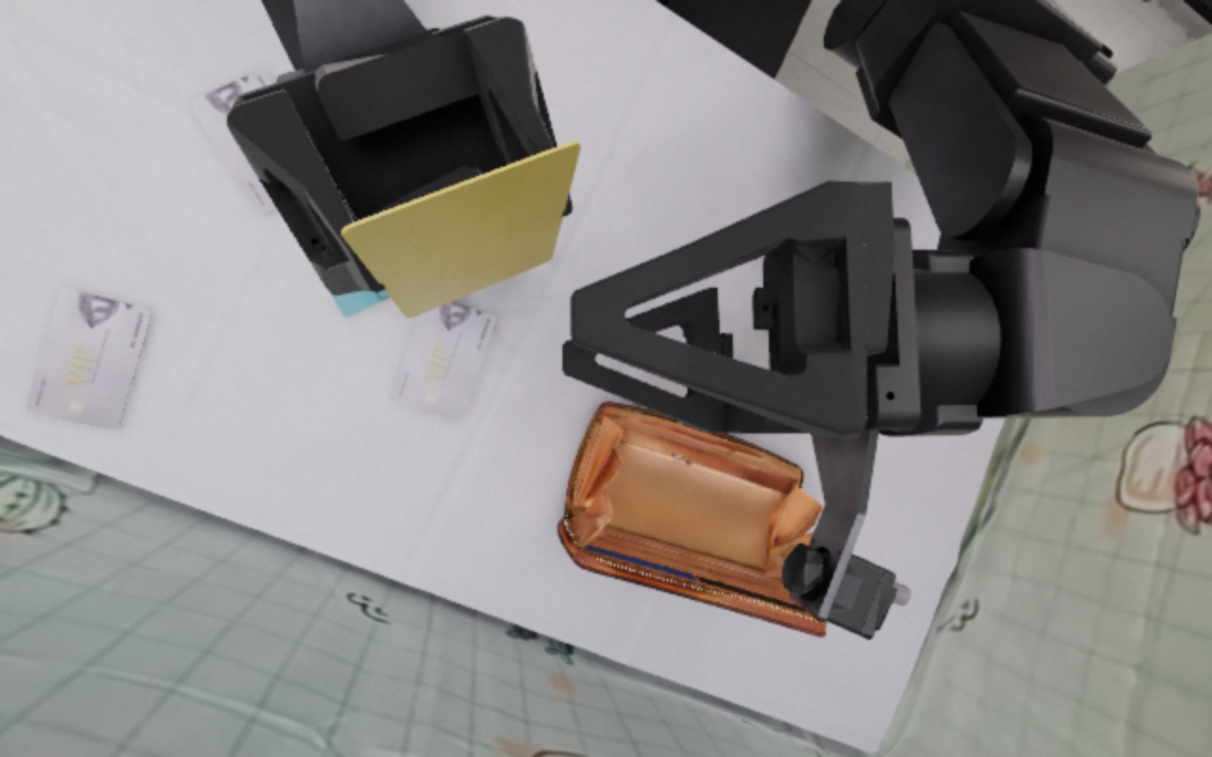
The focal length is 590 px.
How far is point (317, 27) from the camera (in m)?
0.204
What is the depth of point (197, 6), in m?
0.403
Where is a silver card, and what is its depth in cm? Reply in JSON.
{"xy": [440, 358], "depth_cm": 45.0}
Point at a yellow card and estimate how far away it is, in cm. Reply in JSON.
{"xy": [402, 248], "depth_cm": 14.1}
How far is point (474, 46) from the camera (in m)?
0.191
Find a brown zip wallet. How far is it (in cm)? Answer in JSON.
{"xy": [731, 508], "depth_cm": 49.1}
